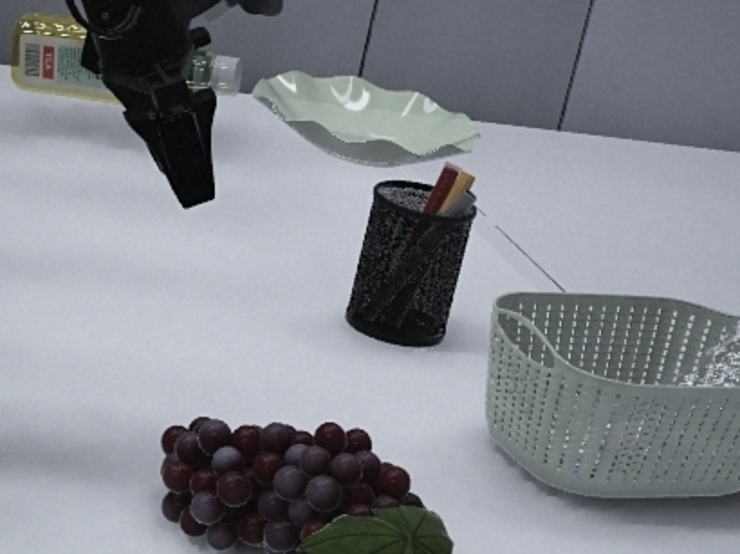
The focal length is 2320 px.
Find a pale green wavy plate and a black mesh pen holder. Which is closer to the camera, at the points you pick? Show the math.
Pale green wavy plate: pixel (407, 120), depth ≈ 235.8 cm
Black mesh pen holder: pixel (399, 296), depth ≈ 180.3 cm
Comparison: 180.3 < 235.8
Answer: black mesh pen holder
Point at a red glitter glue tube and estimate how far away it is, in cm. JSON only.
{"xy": [432, 208], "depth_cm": 183.1}
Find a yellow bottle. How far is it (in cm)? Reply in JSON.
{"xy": [60, 38], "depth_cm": 213.9}
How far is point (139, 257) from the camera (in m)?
1.881
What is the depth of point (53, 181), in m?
2.014
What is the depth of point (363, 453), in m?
1.410
